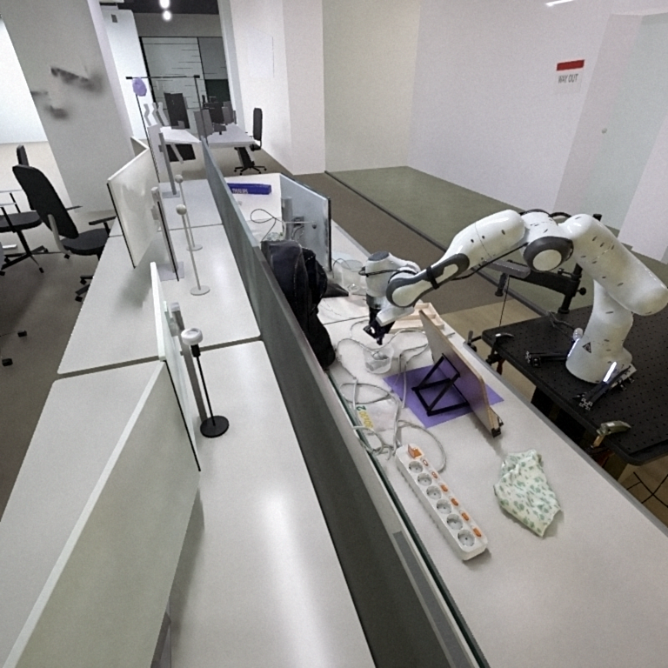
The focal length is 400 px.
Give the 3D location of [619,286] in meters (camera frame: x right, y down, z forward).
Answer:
(0.803, -0.133, 1.117)

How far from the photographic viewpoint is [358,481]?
65.7 cm

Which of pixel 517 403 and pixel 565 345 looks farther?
pixel 565 345

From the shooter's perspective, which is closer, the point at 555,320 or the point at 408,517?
the point at 408,517

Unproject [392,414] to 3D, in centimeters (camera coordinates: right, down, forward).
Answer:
(19.2, 26.3, 129.9)

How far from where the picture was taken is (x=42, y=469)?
1136 mm

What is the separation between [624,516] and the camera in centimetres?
99.8

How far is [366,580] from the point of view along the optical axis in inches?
28.29

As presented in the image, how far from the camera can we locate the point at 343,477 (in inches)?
29.73

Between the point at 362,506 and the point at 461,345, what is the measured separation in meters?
1.097

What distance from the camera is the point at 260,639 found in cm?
78.9

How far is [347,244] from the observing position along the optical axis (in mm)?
2580

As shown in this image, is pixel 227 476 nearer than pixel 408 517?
No

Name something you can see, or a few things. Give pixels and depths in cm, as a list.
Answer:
- wooden board (444,352): 131.0 cm
- clear round container (369,360): 144.7 cm
- white power strip (454,514): 96.3 cm
- purple sheet (414,405): 132.8 cm
- clear plastic container (347,277): 197.1 cm

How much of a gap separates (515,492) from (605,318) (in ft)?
2.062

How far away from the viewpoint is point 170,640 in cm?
78.6

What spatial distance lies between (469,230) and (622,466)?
1427 millimetres

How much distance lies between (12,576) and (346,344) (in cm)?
118.5
